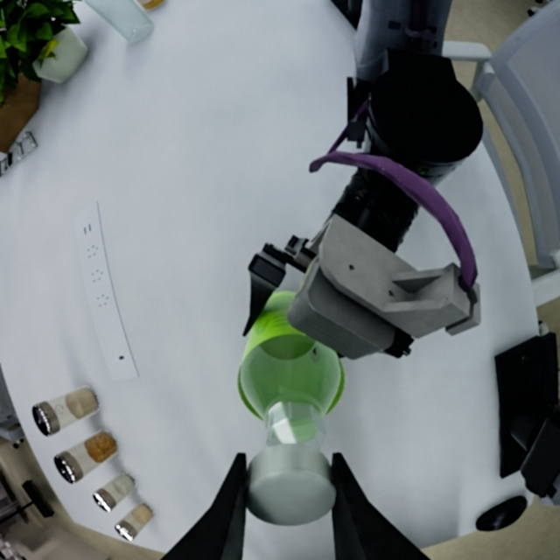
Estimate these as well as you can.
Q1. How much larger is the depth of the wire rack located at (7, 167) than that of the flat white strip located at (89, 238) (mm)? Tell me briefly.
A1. By about 87 millimetres.

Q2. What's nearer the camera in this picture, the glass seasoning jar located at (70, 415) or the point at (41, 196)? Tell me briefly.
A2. The glass seasoning jar located at (70, 415) is closer to the camera.

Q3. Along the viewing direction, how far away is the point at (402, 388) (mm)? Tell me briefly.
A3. Roughly 306 millimetres.

